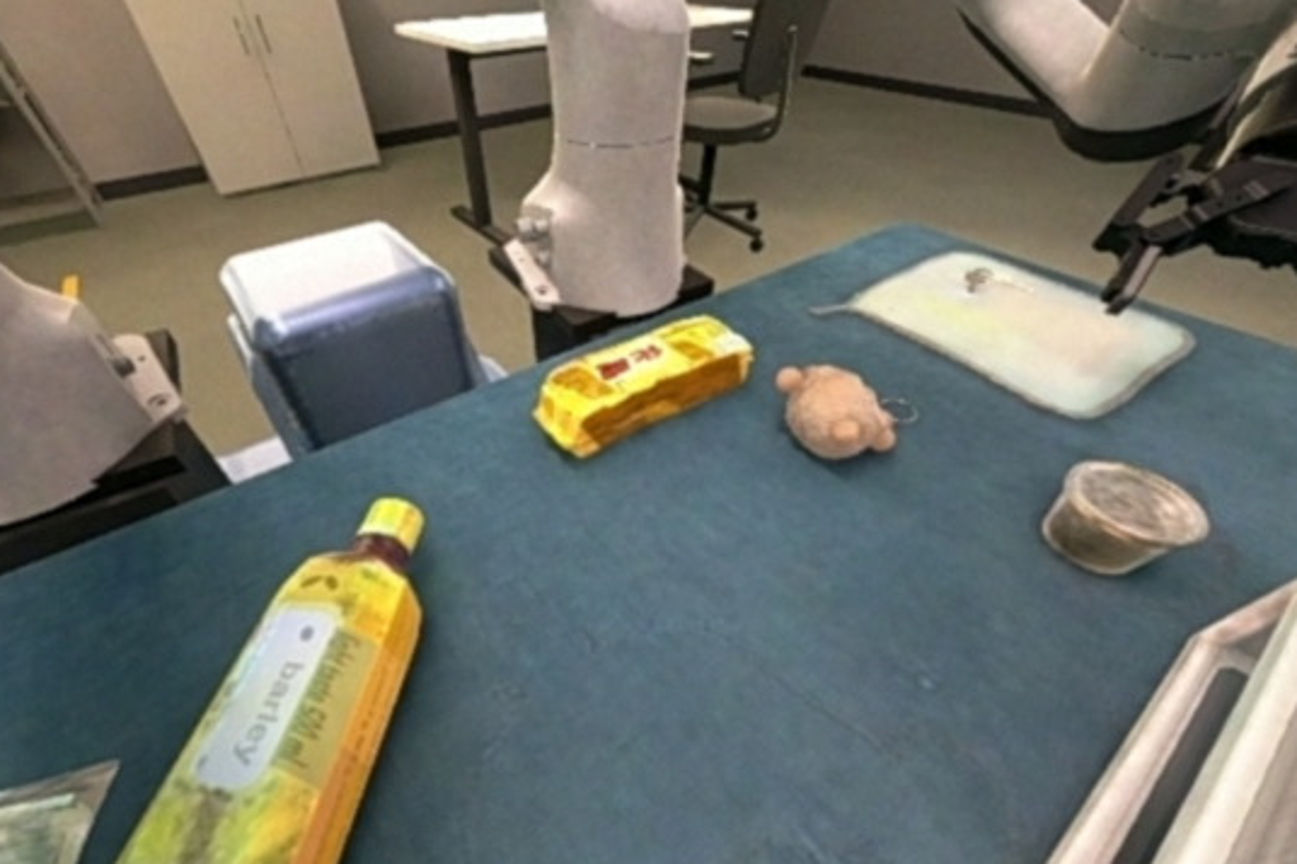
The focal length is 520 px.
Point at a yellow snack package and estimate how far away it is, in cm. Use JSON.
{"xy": [625, 400], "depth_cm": 36.9}
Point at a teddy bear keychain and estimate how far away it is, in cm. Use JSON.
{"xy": [843, 419], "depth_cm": 34.1}
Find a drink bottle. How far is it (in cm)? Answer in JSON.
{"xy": [284, 785], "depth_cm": 18.3}
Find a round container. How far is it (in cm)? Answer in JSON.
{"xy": [1065, 531], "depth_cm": 30.7}
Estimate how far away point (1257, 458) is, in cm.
37.1
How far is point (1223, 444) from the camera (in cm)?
38.2
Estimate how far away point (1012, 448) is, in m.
0.382
